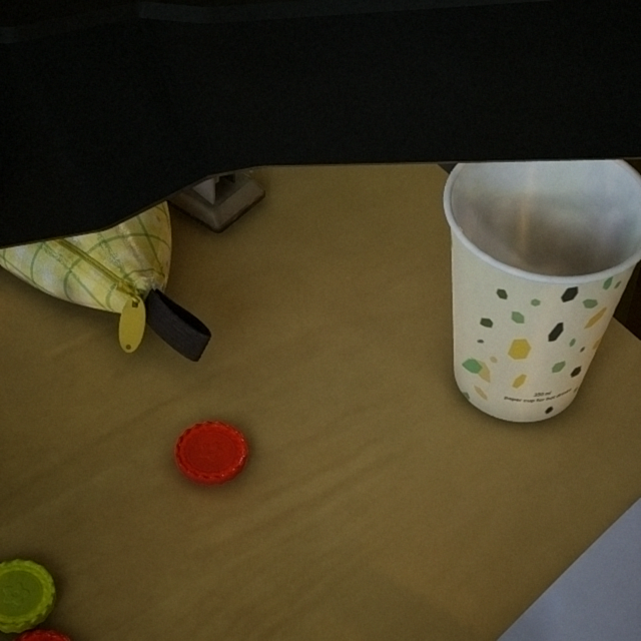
Find the distance between the red disc located at <208, 455> and the camera.
669 millimetres
Compute the depth of pixel <594, 97> in camera coordinates.
245 millimetres
Find the distance between the red disc located at <208, 455> and pixel <276, 445>.
32 millimetres
Guess how far pixel <419, 512> is from the lens.
659 millimetres
Along the viewing direction, how far away is pixel <58, 405>?
691 millimetres
Need the camera-distance difference: pixel <438, 341> minus pixel <195, 585>.
97 millimetres
